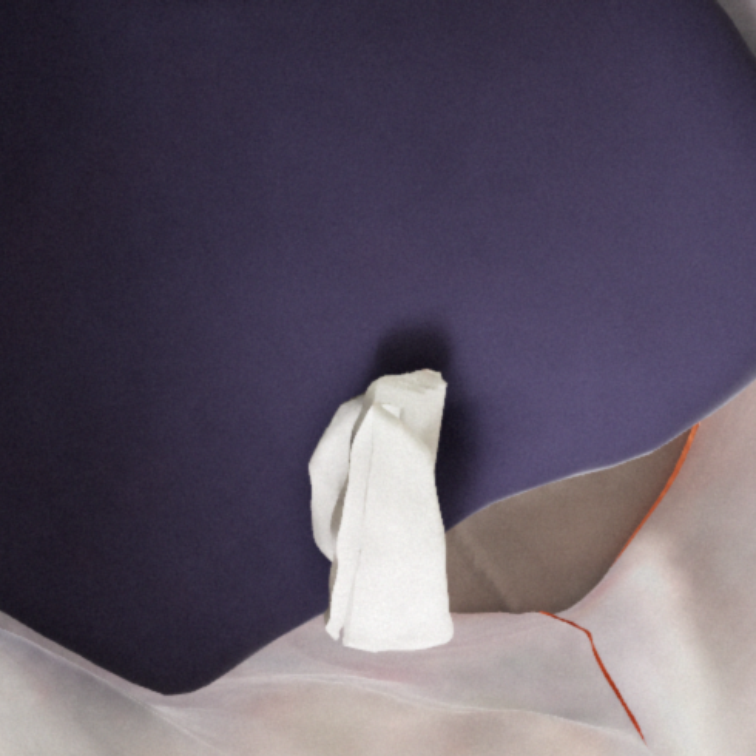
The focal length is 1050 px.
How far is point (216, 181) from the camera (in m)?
0.279
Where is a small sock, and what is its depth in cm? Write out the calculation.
Position in the image: (389, 583)
Endpoints: (375, 381), (384, 650)
Size in the image = √((384 - 375)² + (650 - 381)²) = 269 px
True size ≈ 8.0 cm
Depth = focal length · true size / size in the image = 1050 · 8.0 / 269 = 31.2 cm
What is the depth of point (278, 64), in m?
0.271
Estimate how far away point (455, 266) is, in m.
0.307
